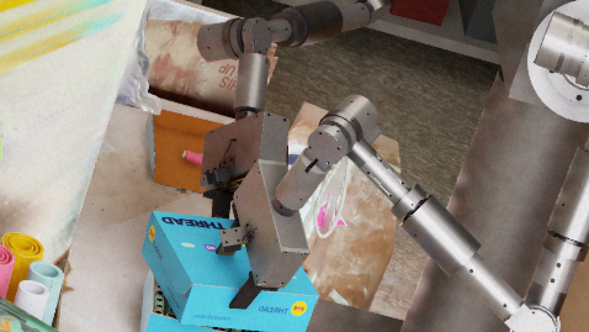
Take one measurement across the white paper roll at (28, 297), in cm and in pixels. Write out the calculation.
True span ≈ 4.2 cm
Edges: (16, 294), (46, 303)
Apparent span = √((46 - 16)² + (303 - 294)²) = 31 px
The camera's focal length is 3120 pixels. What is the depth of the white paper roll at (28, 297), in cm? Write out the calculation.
Depth = focal length × true span / apparent span = 3120 × 4.2 / 31 = 422.7 cm
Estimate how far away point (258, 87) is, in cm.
439.0
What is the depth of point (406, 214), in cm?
402.5
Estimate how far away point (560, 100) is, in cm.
423.7
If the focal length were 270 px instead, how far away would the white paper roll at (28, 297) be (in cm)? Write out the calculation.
Depth = focal length × true span / apparent span = 270 × 4.2 / 31 = 36.6 cm
